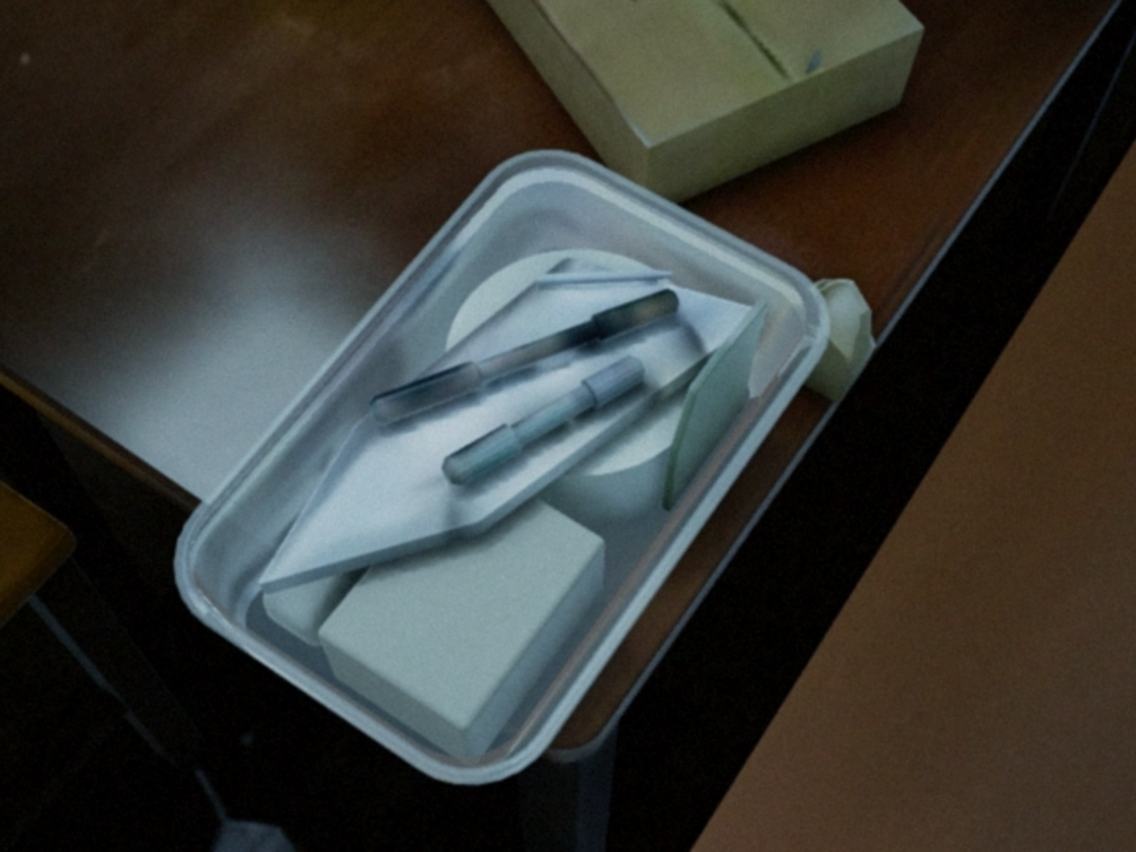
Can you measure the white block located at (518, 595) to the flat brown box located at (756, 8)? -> about 32.9 cm
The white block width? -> about 10.1 cm
